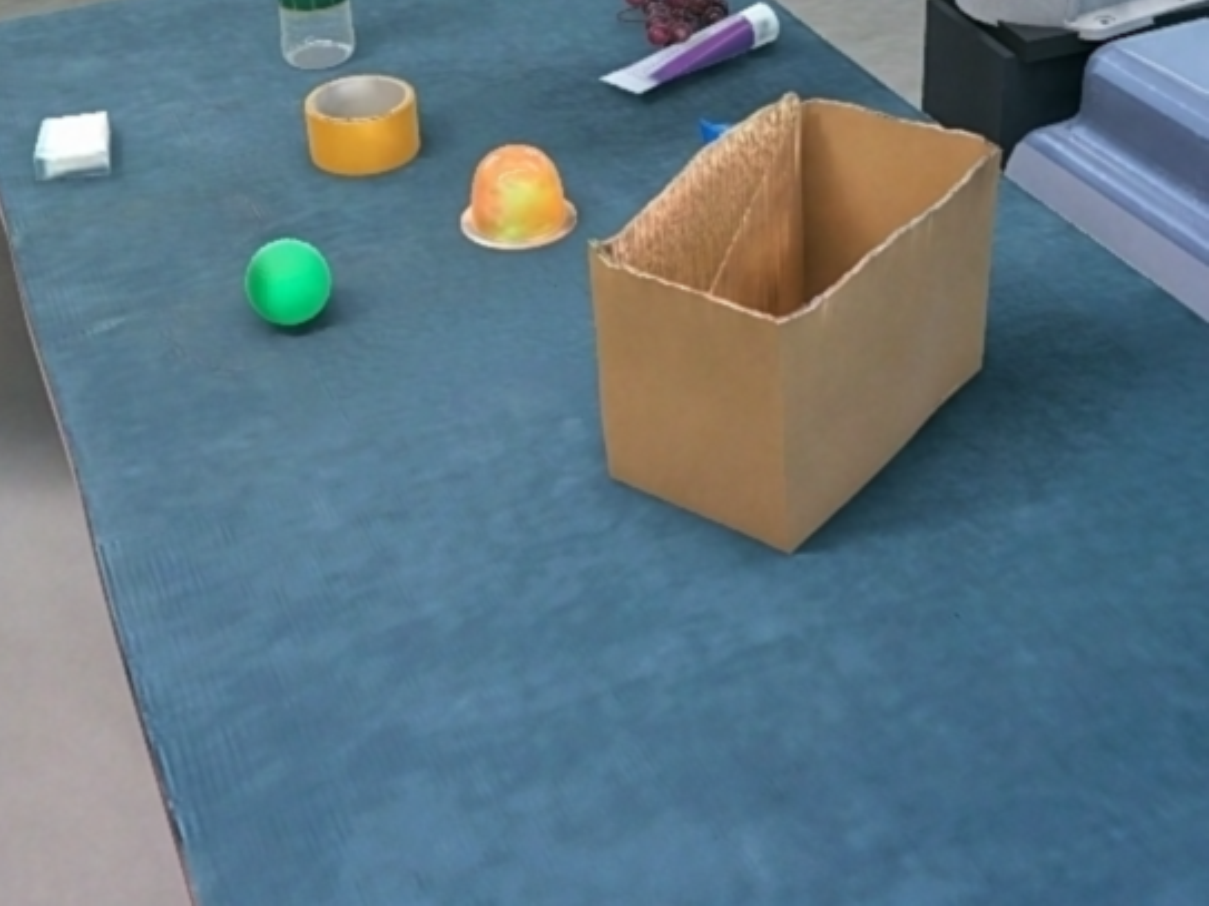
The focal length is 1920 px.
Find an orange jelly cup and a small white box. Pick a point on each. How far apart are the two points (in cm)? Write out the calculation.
Orange jelly cup: pixel (499, 210), depth ≈ 139.7 cm
Small white box: pixel (56, 154), depth ≈ 157.2 cm
Difference across the image ≈ 35.3 cm
Depth difference = 157.2 − 139.7 = 17.5 cm
Straight-line distance = √(difference across the image² + depth difference²) = √(35.3² + 17.5²) = 39.4 cm
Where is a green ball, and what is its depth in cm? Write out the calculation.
Location: (295, 268)
Opposite edges: (287, 240), (287, 325)
Span in the image = 325 − 240 = 85 px
Actual span ≈ 5.8 cm
Depth = focal length × actual span / span in the image = 1920 × 5.8 / 85 = 131.0 cm
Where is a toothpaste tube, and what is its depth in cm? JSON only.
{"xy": [706, 52], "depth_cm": 160.3}
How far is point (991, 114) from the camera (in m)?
1.630
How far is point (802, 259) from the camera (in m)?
1.267
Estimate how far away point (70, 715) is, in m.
2.110
